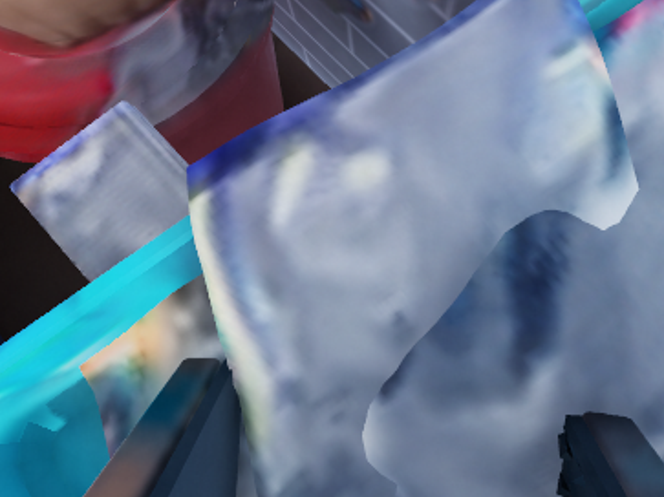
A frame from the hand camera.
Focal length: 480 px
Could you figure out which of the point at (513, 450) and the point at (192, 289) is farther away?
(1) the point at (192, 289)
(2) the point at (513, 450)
1
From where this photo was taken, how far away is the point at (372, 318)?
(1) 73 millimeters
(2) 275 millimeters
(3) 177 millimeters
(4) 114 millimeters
1
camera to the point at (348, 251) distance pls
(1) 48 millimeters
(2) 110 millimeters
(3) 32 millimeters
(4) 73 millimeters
4
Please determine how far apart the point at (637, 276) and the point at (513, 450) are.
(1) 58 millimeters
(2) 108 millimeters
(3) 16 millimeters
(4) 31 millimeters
4
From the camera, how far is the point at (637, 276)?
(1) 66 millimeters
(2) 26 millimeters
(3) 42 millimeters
1
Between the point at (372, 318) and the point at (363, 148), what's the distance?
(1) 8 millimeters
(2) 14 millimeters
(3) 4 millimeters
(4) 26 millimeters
4
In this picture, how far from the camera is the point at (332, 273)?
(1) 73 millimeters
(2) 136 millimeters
1
